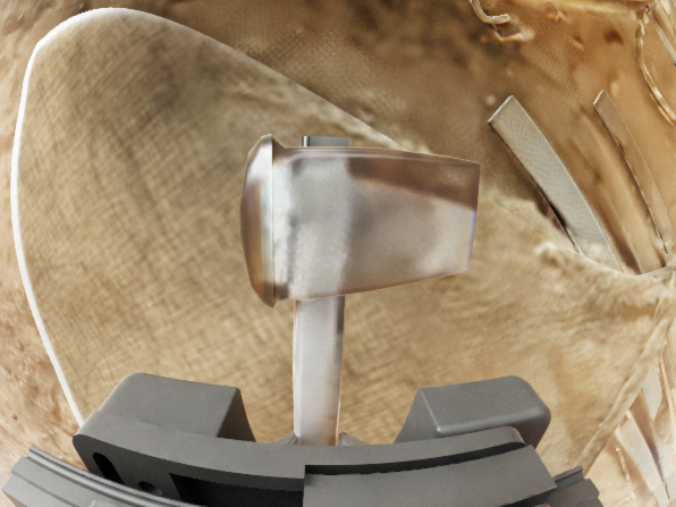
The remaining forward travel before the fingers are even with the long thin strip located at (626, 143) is 62 millimetres.
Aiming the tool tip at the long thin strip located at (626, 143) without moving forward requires 217 millimetres to the right and 144 millimetres up.
